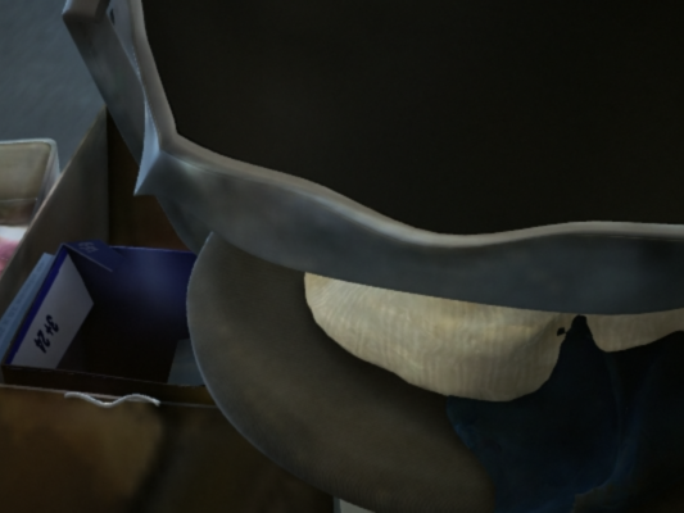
1. Distance, the dark blue clothing at (530, 457) to the surface at (91, 389) (meters)?
0.98 m
2. How do the surface at (168, 187) and the surface at (107, 508) compare, which is closer to the camera?
The surface at (168, 187)
3. Need to know the nearer one: the surface at (469, 263) or the surface at (91, 389).
The surface at (469, 263)
4. Say the depth of the dark blue clothing at (530, 457). I need it in meters.
1.75 m
5. What distance is there between the surface at (168, 187) and the surface at (19, 446) (meters)?
1.00 m
6. The surface at (19, 446) — depth (meters)?
2.69 m
